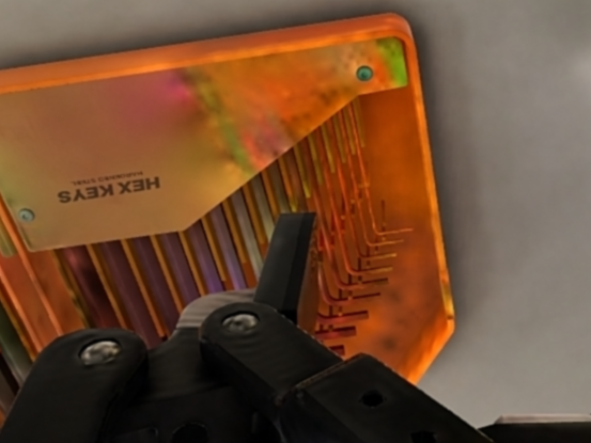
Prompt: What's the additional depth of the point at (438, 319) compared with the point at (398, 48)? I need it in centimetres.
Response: 6.8 cm

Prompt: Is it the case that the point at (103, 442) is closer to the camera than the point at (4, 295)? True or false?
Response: true

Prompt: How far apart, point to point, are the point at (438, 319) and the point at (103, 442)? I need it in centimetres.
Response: 19.3 cm

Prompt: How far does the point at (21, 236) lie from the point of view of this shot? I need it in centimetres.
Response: 25.3 cm

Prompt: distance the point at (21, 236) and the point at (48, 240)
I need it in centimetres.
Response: 0.8 cm

